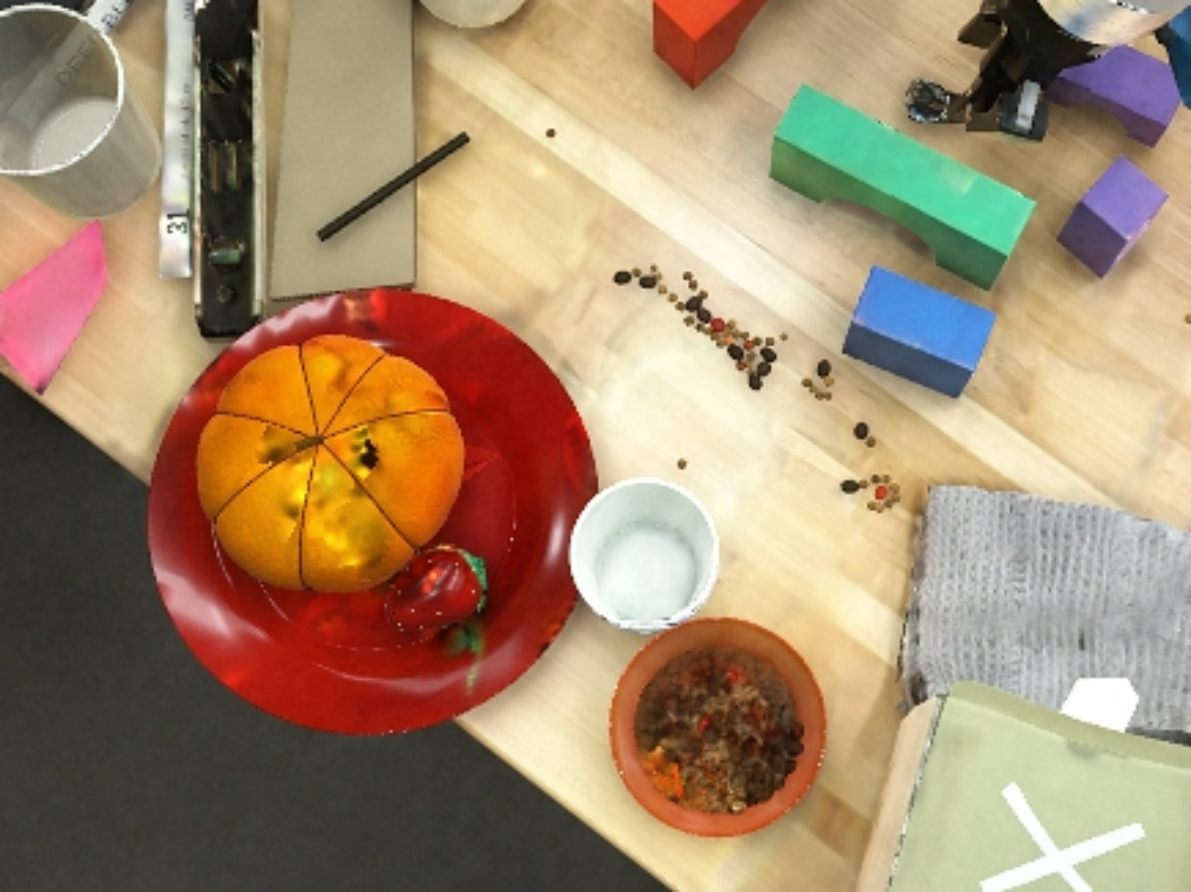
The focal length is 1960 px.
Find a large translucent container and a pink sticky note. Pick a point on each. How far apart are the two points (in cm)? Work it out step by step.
Large translucent container: pixel (50, 113), depth: about 117.9 cm
Pink sticky note: pixel (17, 327), depth: about 114.0 cm
Offset in the image plane: about 13.0 cm
Depth offset = 117.9 - 114.0 = 3.9 cm
Straight-line distance = sqrt(offset in the image plane^2 + depth offset^2) = sqrt(13.0^2 + 3.9^2) = 13.6 cm
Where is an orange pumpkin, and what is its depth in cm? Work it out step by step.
Pixel: (314, 459)
Edges: (269, 584), (384, 354)
Apparent size = sqrt((384 - 269)^2 + (584 - 354)^2) = 257 px
Physical size: about 13.8 cm
Distance = focal length * physical size / apparent size = 1960 * 13.8 / 257 = 105.2 cm
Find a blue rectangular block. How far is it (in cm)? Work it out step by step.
Pixel: (917, 314)
Edges: (856, 308), (979, 357)
Apparent size = sqrt((979 - 856)^2 + (357 - 308)^2) = 132 px
Physical size: about 7.4 cm
Distance = focal length * physical size / apparent size = 1960 * 7.4 / 132 = 109.9 cm
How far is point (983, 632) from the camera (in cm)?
110.8
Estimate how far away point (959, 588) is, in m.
1.112
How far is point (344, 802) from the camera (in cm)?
206.6
